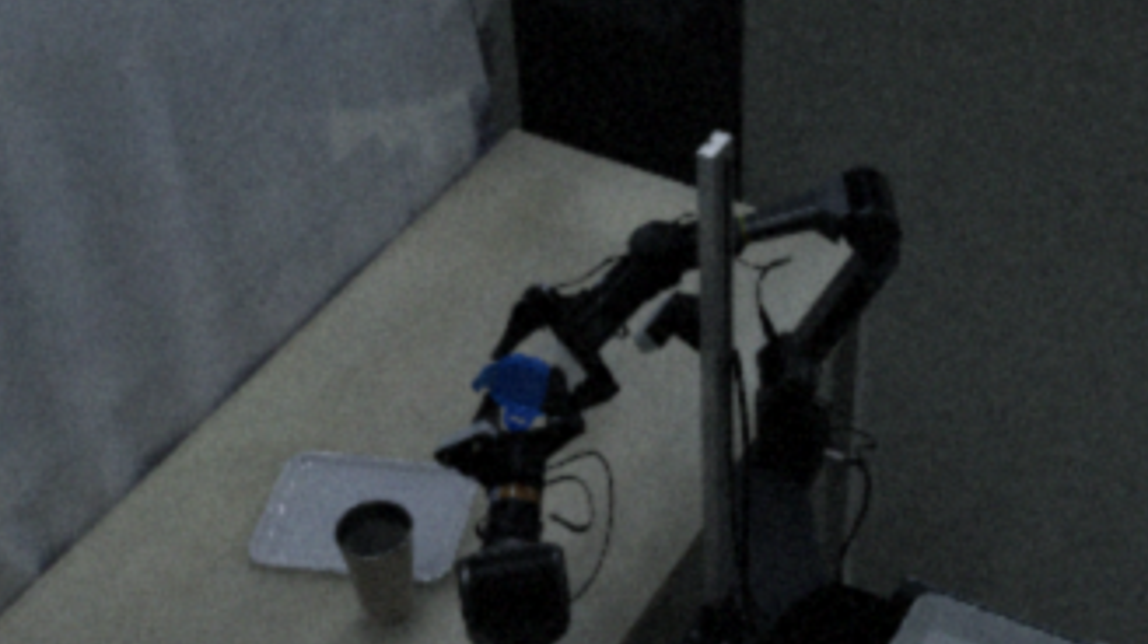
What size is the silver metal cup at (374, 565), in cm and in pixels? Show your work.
Actual size ≈ 15.3 cm
Endpoints: (374, 500), (374, 625)
Apparent size = 625 − 500 = 125 px
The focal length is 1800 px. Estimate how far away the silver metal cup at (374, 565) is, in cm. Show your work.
Distance from the camera = focal length × actual size ÷ apparent size = 1800 × 15.3 ÷ 125 = 220.3 cm
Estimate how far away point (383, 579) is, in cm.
210.2
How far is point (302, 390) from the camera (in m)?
2.472
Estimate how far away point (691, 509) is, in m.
2.333
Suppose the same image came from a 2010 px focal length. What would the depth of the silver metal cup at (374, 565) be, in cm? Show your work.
Distance from the camera = focal length × actual size ÷ apparent size = 2010 × 15.3 ÷ 125 = 246.0 cm
